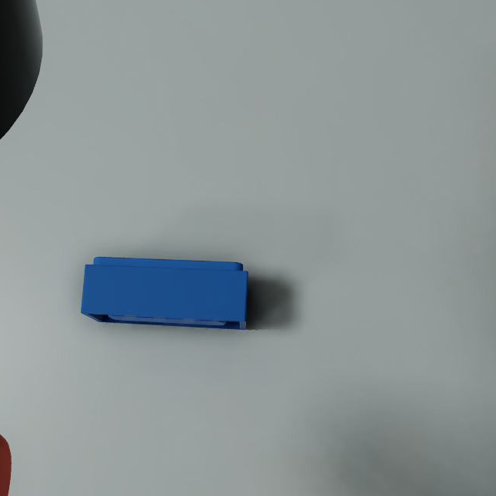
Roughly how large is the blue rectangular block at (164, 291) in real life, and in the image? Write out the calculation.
Real size: about 3.2 cm
Endpoints: (83, 287), (247, 296)
Size in the image = sqrt((247 - 83)^2 + (296 - 287)^2) = 164 px
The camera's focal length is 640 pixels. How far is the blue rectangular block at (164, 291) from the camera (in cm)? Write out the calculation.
Distance = focal length * real size / size in the image = 640 * 3.2 / 164 = 12.5 cm
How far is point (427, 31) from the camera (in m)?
0.14
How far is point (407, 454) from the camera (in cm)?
12.7
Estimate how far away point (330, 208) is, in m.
0.14
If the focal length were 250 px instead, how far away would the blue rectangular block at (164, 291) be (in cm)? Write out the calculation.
Distance = focal length * real size / size in the image = 250 * 3.2 / 164 = 4.9 cm
